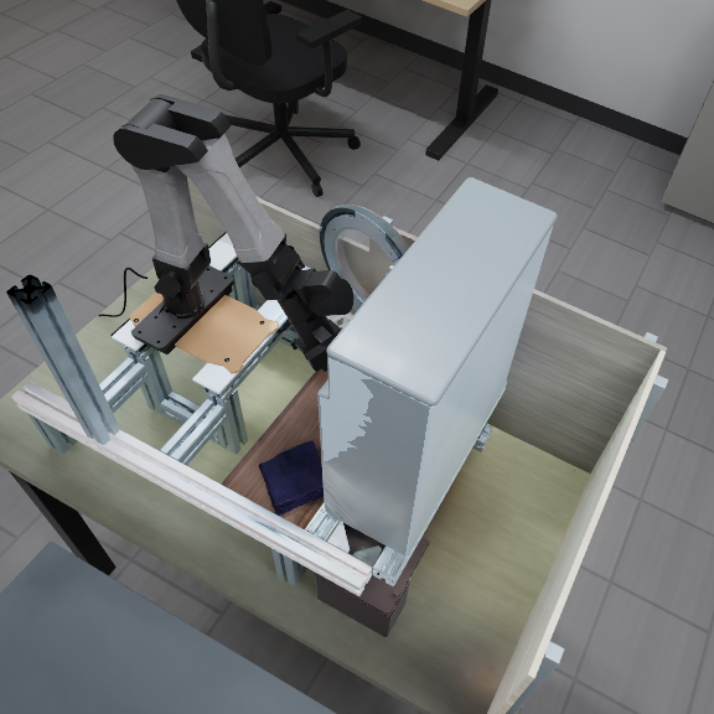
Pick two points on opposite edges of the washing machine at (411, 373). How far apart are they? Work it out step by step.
Actual size ≈ 55.9 cm
Endpoints: (331, 515), (514, 195)
Size in the image = sqrt((514 - 331)^2 + (515 - 195)^2) = 369 px
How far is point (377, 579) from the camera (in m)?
1.136
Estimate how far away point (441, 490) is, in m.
1.150
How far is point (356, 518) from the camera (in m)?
1.103
